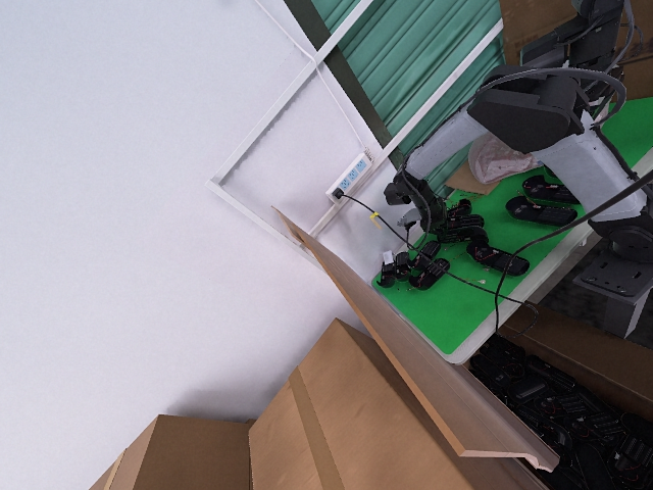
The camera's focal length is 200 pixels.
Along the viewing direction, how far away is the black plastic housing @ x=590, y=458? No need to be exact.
0.61 meters

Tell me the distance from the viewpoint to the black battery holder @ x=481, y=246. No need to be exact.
0.59 meters

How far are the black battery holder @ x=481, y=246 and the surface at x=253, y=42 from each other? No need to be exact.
0.80 meters

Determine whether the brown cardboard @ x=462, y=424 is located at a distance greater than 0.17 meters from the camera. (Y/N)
N

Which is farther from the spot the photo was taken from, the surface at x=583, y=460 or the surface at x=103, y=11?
the surface at x=583, y=460

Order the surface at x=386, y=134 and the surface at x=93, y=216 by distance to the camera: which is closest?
the surface at x=93, y=216

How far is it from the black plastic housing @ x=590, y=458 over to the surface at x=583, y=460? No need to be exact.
0.02 meters

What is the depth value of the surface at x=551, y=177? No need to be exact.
0.57 meters

